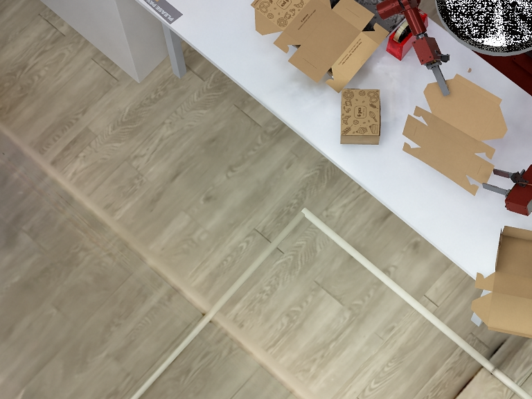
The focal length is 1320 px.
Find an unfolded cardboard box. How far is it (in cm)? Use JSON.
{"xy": [444, 131], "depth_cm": 403.1}
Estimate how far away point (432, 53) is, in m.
3.902
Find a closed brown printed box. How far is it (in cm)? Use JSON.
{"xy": [357, 111], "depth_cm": 425.8}
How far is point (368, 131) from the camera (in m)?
4.232
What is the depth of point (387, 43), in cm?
437.5
